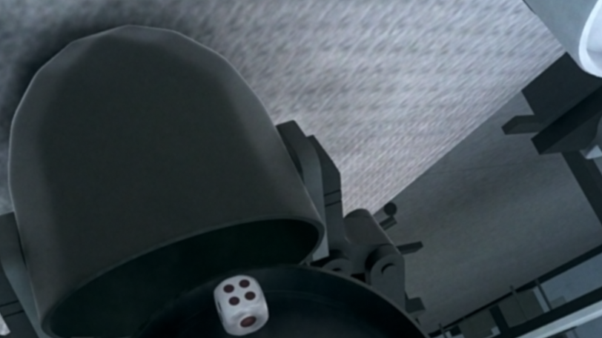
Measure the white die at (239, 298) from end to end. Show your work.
Actual size ~ 1.5 cm
Opposite edges: (232, 277), (250, 332)
Size in the image = sqrt((250 - 232)**2 + (332 - 277)**2) = 58 px
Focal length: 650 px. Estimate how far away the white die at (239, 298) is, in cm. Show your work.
Depth = focal length * actual size / size in the image = 650 * 1.5 / 58 = 16.8 cm
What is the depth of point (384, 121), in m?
0.28
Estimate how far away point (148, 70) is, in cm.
15.1
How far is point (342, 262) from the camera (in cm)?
19.9
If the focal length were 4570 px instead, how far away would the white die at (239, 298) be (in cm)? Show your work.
Depth = focal length * actual size / size in the image = 4570 * 1.5 / 58 = 118.2 cm
